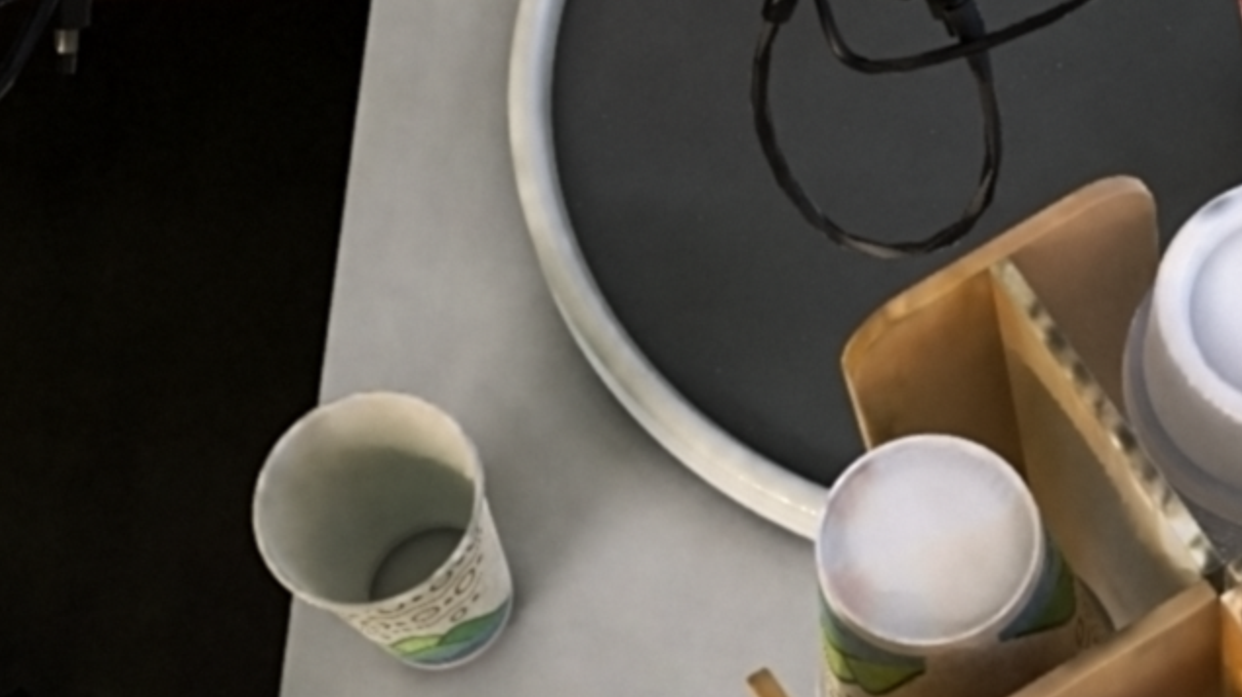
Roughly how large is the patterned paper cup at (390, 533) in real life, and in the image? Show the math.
Actual size ≈ 8.6 cm
Endpoints: (340, 616), (460, 421)
Size in pixels = √((460 − 340)² + (616 − 421)²) = 229 px
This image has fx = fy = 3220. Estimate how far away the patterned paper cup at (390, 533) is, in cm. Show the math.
Depth = focal length × actual size / size in pixels = 3220 × 8.6 / 229 = 120.9 cm
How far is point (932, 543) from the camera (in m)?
0.828
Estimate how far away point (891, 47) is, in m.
1.373
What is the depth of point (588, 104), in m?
1.379
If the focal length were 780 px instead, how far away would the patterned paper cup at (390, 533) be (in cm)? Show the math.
Depth = focal length × actual size / size in pixels = 780 × 8.6 / 229 = 29.3 cm
